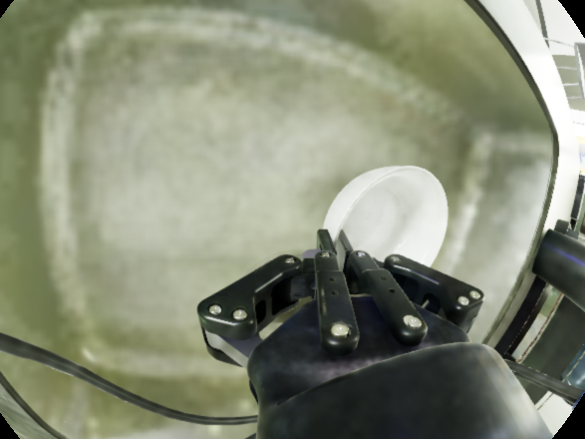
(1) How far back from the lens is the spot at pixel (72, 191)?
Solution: 5.9 inches from the camera.
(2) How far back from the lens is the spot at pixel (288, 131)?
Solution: 7.9 inches from the camera.
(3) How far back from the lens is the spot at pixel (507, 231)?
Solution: 9.3 inches from the camera.
